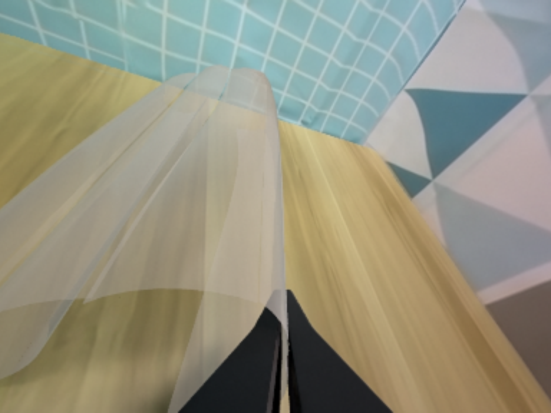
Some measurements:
Tell me how far into the scene the surface at [347, 152] sits, measured from the camera. Answer: ~17.8 in
What's the spatial distance between the surface at [401, 271] and the surface at [329, 181]? Answer: ~6.1 in
Can you tell how far the surface at [48, 141] is from the camera? Answer: ~8.5 in
Can you tell how far the surface at [455, 291] is from the camera? Answer: ~12.0 in
Please determine how far apart the surface at [134, 366] and the surface at [347, 152] are. Answer: ~16.8 in
distance camera the surface at [401, 271] Answer: ~11.3 in
